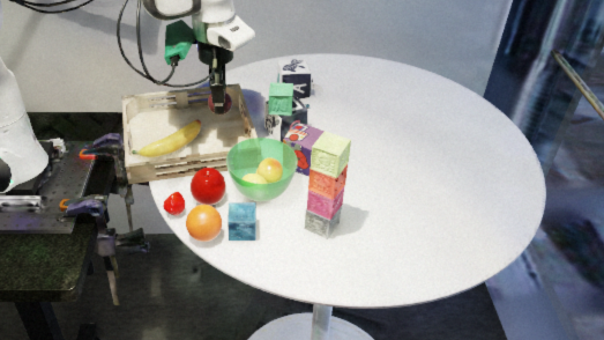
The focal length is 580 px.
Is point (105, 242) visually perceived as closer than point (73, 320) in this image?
Yes

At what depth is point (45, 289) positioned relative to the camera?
1063 millimetres

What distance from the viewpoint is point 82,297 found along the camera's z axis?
90.01 inches

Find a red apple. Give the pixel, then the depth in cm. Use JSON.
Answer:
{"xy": [210, 189], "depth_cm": 116.9}

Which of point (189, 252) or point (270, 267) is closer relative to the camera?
point (270, 267)

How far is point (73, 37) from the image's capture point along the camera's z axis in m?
1.941

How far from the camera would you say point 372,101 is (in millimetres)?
1545

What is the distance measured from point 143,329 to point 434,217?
1417mm

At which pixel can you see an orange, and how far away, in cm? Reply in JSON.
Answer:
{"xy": [208, 222], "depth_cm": 108.8}

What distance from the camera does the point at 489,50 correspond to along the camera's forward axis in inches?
82.69

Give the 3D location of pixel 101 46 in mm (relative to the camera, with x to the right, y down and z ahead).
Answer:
(-699, -428, 1971)

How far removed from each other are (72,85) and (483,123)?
1424mm

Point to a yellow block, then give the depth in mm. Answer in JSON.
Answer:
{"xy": [329, 153], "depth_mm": 1027}

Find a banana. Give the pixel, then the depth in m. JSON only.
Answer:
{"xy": [153, 148], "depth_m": 1.296}

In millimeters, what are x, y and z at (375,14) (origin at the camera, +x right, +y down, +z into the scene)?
(246, -521, 1978)

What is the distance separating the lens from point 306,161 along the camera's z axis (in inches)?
50.19

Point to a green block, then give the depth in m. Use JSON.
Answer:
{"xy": [281, 103], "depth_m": 1.322}

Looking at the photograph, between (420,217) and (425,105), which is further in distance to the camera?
(425,105)

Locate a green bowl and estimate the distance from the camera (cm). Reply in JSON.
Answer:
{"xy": [251, 152], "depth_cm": 127.1}

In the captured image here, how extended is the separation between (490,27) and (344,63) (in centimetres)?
65.1

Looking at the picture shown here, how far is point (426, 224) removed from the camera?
1.202 meters

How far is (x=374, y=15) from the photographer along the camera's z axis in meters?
1.980

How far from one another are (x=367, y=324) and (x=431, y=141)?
3.570ft
